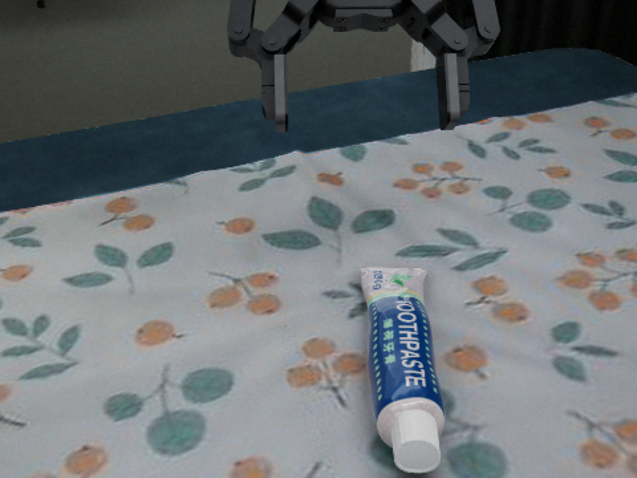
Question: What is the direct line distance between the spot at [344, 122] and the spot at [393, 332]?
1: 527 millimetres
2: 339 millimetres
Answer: 2

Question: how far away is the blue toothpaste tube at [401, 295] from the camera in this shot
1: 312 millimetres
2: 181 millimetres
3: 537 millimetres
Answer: 3

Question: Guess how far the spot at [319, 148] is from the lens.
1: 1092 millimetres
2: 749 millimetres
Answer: 2

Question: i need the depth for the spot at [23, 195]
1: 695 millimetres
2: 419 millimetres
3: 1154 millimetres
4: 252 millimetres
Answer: 1

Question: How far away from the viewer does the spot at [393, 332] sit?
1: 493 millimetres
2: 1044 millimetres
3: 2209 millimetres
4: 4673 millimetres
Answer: 1

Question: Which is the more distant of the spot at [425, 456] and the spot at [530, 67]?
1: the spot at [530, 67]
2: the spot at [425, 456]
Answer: 1

